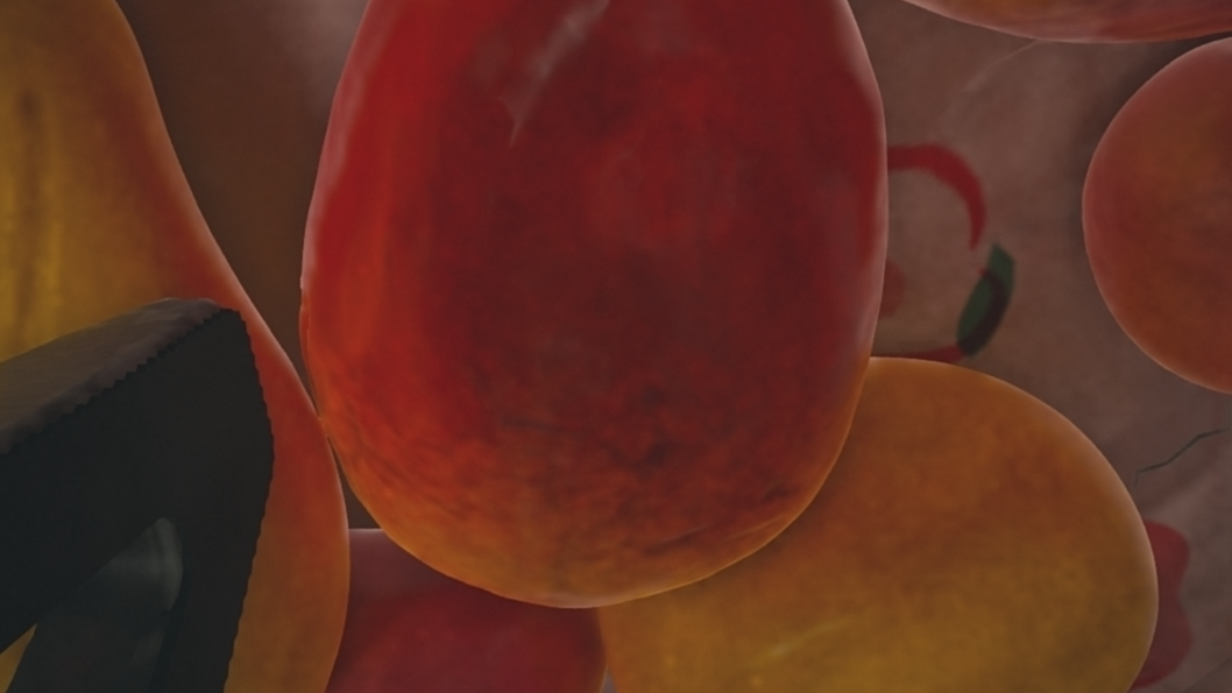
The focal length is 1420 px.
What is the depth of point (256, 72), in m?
0.135
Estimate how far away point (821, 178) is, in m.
0.109
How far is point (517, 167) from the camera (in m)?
0.101
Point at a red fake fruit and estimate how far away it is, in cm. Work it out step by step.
Location: (686, 366)
Edges: (322, 146), (884, 259)
Apparent span = √((884 − 322)² + (259 − 146)²) = 573 px
Actual span ≈ 4.6 cm
Distance from the camera = focal length × actual span / apparent span = 1420 × 4.6 / 573 = 11.4 cm
